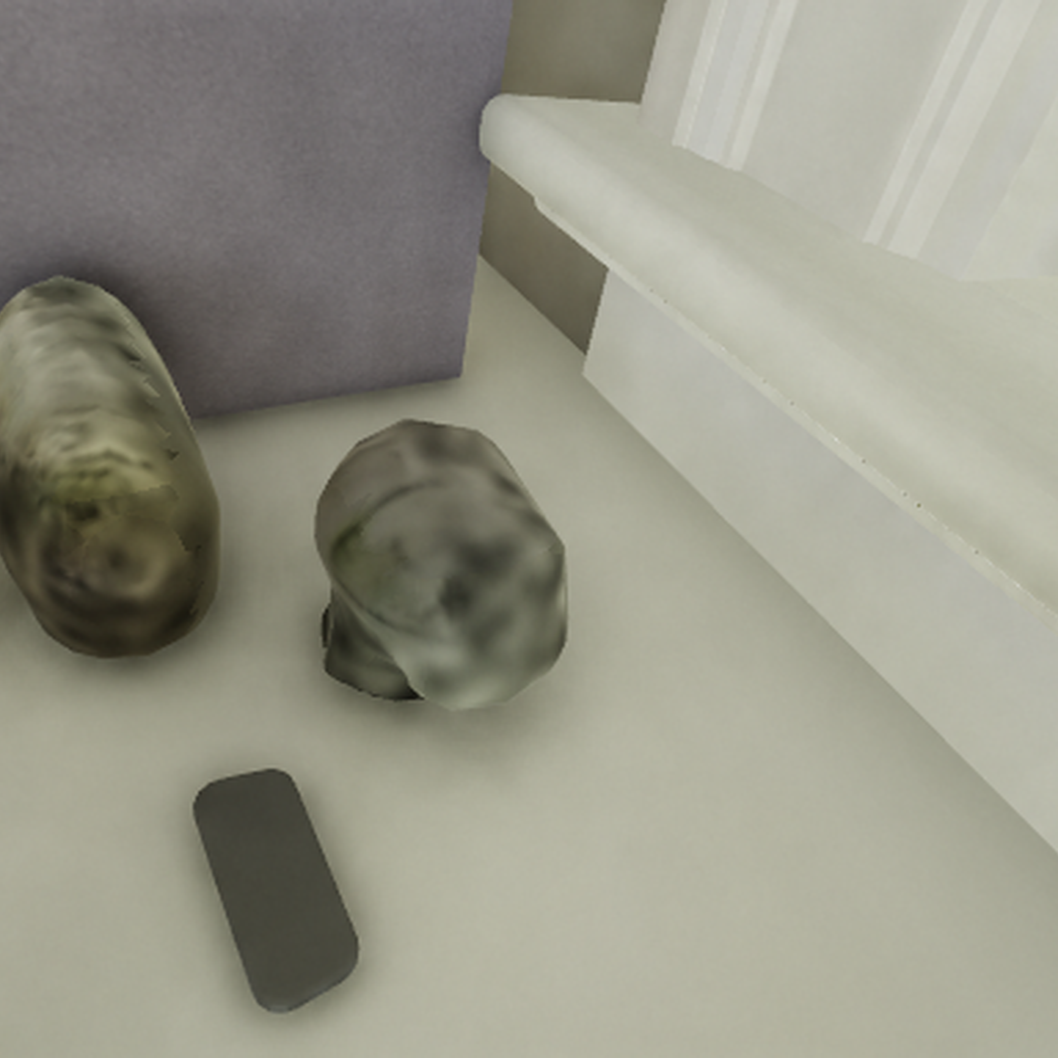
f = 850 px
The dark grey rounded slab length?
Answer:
Along its longest axis, the dark grey rounded slab measures 0.041 metres.
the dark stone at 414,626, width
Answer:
Width-wise, the dark stone at 414,626 comes in at 0.045 metres.
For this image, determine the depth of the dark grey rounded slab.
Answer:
The dark grey rounded slab has a depth from the camera of 0.132 metres.
